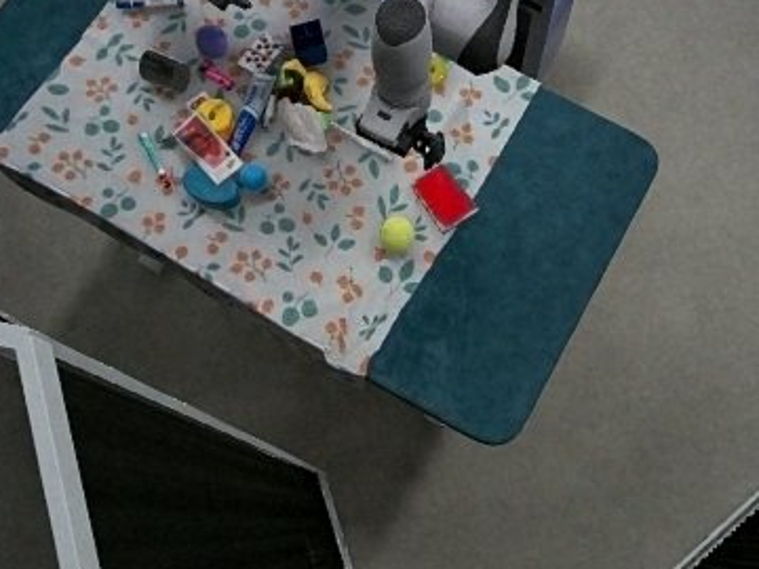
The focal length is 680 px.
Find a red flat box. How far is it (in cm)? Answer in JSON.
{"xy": [441, 199], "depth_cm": 135.2}
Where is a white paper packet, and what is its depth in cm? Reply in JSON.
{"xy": [306, 119], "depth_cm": 137.8}
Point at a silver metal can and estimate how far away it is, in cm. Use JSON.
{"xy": [159, 66], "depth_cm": 136.3}
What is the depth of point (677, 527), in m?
1.94
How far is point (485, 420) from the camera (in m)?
1.27
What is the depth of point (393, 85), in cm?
98.4
